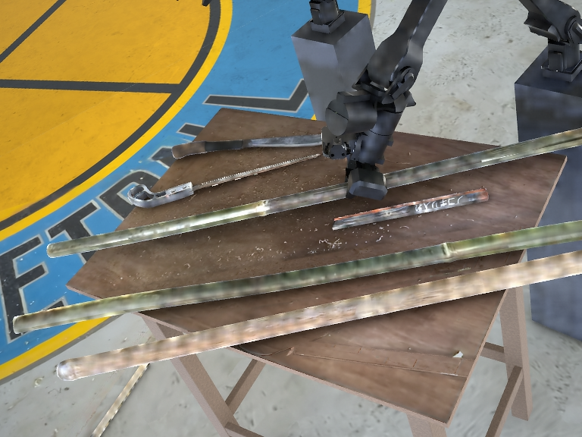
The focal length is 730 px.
(1) Camera-to-machete at (277, 141) range? A rough figure will do.
Solution: 5 feet
(2) I need the actual distance from the spot at (277, 112) to the machete at (277, 141), not the on-screen one. A rough figure will do.
Solution: 5 feet
(3) What's the camera's distance to the light tan bamboo stick at (351, 312)? A rough figure will do.
Solution: 4 feet
(4) The thin pale strip at (100, 428) vs the green bamboo pole at (114, 236): is the first one nearer the camera? Reply YES or NO.
Solution: NO
